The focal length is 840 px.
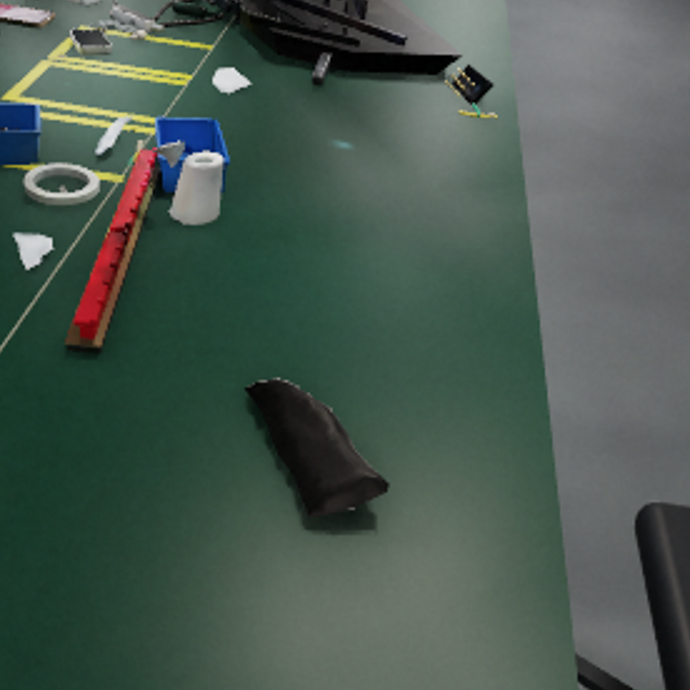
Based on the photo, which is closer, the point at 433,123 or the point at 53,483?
the point at 53,483

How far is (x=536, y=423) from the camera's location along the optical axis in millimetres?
914

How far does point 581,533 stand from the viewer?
1.778 metres

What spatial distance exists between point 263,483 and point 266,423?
0.087 metres

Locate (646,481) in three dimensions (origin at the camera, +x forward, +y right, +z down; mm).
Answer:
(1938, 705, 326)

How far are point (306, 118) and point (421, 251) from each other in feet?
1.483

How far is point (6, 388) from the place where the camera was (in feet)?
2.840

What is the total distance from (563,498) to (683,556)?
0.695 m

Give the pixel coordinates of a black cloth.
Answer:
[298, 428]

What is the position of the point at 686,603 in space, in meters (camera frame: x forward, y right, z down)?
(1.096, 0.462, 0.353)

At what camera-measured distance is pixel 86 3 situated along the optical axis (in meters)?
1.858

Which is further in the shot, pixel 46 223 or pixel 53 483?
pixel 46 223

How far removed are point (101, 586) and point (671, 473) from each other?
162.4 cm

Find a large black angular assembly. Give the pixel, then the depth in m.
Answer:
[298,16], 1.744 m

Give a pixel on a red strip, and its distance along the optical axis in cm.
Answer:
(121,253), 103.8 cm

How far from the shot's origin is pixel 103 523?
73.3 centimetres

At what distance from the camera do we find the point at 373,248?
3.880 ft

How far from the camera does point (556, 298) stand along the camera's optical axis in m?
2.552

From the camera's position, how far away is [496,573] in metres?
0.735
